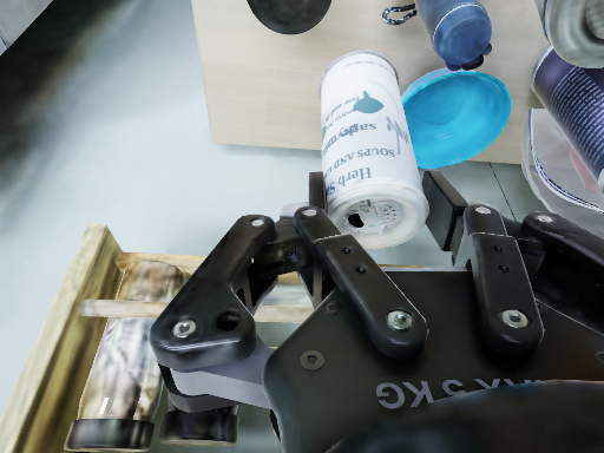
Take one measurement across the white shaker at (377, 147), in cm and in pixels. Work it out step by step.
Physical span ≈ 4.4 cm
Endpoints: (322, 160), (410, 140)
Span in pixels = √((410 − 322)² + (160 − 140)²) = 90 px
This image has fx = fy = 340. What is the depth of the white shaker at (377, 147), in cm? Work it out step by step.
Distance = focal length × physical span / span in pixels = 340 × 4.4 / 90 = 16.6 cm
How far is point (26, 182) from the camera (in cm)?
38.0
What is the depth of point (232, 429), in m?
0.188
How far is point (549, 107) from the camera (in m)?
0.321
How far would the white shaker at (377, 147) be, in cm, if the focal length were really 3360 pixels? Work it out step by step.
Distance = focal length × physical span / span in pixels = 3360 × 4.4 / 90 = 164.3 cm
